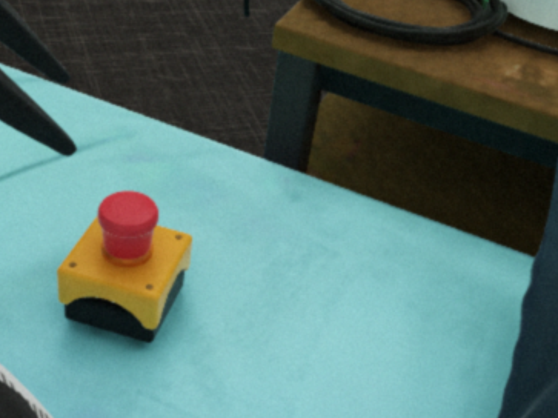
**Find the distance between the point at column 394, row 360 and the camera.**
The point at column 394, row 360 sits about 24.2 in away.

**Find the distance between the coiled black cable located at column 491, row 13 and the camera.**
The coiled black cable located at column 491, row 13 sits about 32.4 in away.

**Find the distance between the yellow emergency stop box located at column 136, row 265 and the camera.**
The yellow emergency stop box located at column 136, row 265 sits about 22.7 in away.

